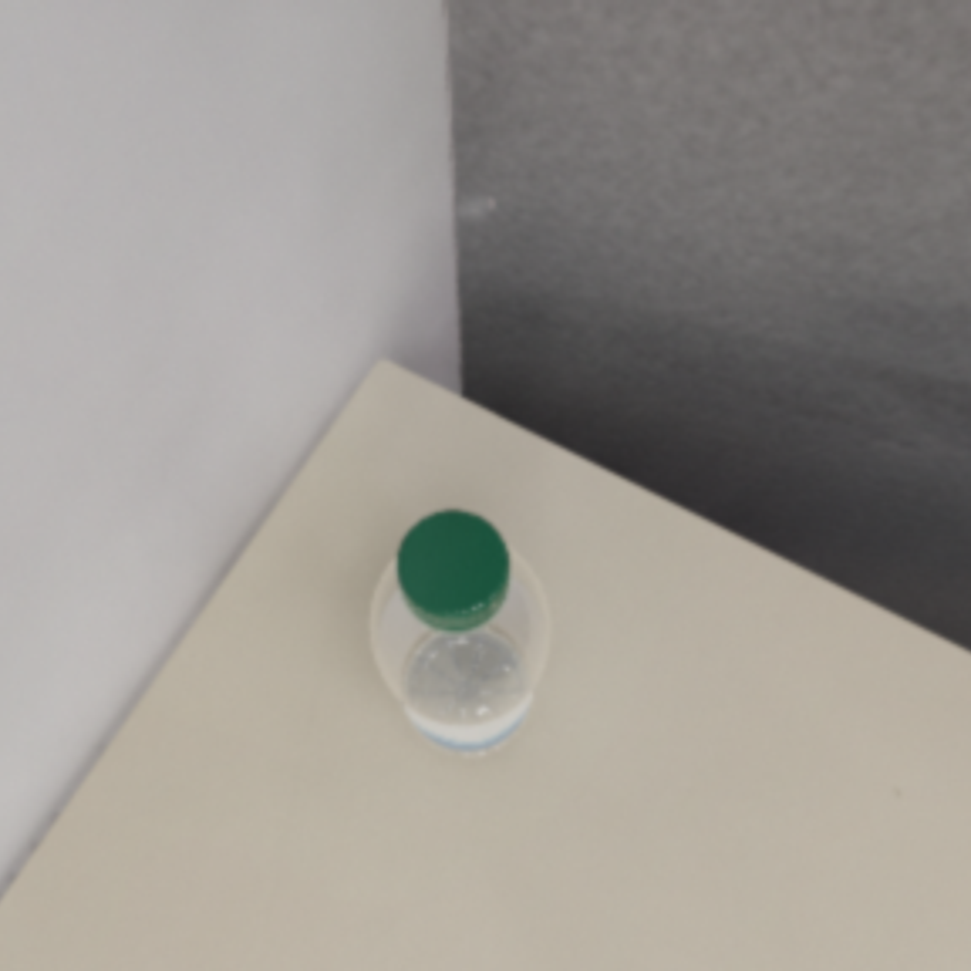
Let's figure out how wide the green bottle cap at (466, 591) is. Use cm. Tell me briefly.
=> About 3.0 centimetres.
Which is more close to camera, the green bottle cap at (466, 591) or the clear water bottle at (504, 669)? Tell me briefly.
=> The nearer one is the green bottle cap.
